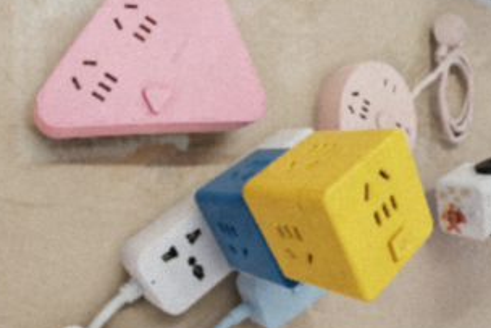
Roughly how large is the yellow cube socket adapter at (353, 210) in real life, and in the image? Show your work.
Physical span ≈ 8.1 cm
Edges: (273, 253), (418, 177)
Apparent span = √((418 − 273)² + (253 − 177)²) = 164 px
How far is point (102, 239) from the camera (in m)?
0.283
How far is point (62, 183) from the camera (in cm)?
26.5
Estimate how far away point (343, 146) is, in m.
0.210
